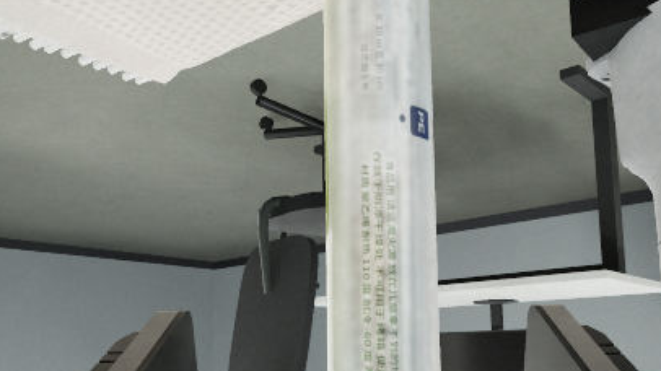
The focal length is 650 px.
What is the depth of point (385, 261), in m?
0.207
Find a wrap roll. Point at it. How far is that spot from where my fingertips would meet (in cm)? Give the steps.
Where the fingertips would meet: pixel (360, 340), depth ≈ 15.5 cm
Wrap roll: pixel (362, 148), depth ≈ 21.3 cm
Ahead = object depth - fingertip depth = 21.3 - 15.5 = 5.8 cm
Right of the fingertips ≈ 0.1 cm
Down from the fingertips ≈ -5.6 cm
Total distance = √(ahead² + right² + down²) = √(5.8² + 0.1² + (-5.6)²) = 8.1 cm
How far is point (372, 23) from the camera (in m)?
0.218
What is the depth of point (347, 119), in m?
0.216
